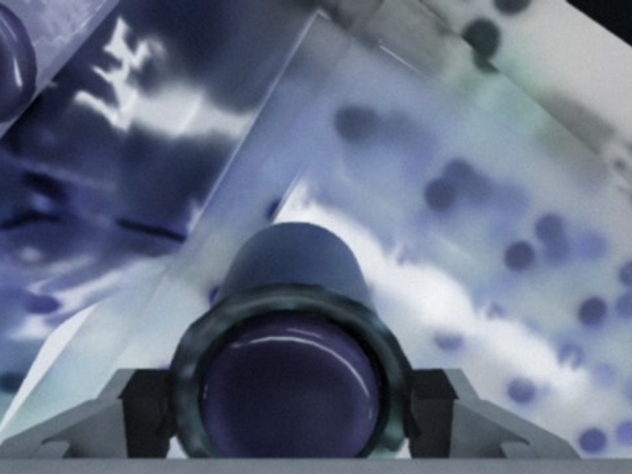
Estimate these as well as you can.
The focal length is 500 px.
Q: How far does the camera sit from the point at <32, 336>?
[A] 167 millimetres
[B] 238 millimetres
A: B
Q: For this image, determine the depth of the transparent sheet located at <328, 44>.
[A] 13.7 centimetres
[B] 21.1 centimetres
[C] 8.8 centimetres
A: B
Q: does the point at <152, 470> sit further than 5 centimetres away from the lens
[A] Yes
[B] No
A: A
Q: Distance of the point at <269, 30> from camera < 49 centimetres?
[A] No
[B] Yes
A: B
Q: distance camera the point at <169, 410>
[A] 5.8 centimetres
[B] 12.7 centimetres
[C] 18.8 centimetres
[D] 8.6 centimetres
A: B
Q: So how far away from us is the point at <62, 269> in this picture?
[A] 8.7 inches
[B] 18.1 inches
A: A
